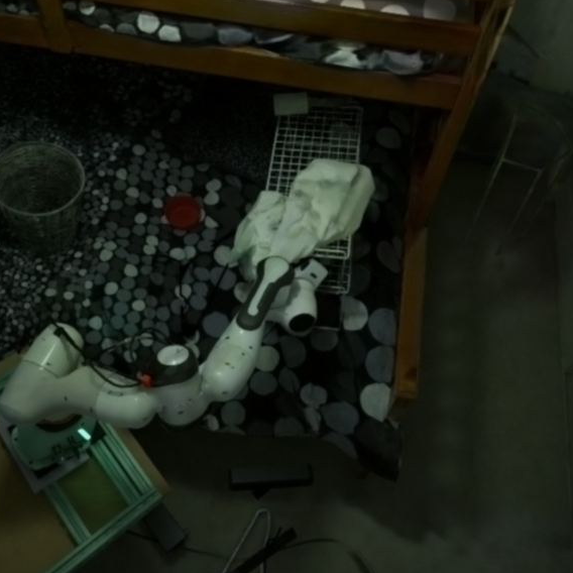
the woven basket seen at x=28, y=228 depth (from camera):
6.9 ft
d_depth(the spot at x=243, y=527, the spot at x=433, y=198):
1.8 ft
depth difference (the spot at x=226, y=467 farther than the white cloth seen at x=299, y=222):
2.9 ft
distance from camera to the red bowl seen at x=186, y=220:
7.9 ft
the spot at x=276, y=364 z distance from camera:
7.1 ft
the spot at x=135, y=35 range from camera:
5.8 ft
